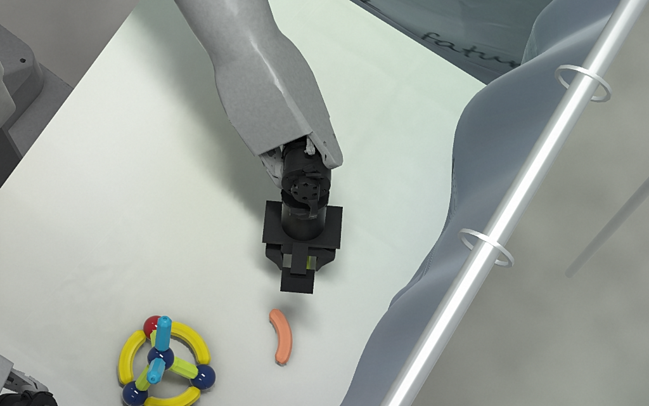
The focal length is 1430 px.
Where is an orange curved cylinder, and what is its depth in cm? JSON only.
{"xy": [276, 314], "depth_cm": 192.8}
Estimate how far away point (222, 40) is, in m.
1.71
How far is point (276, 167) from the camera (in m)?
1.79
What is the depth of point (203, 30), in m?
1.71
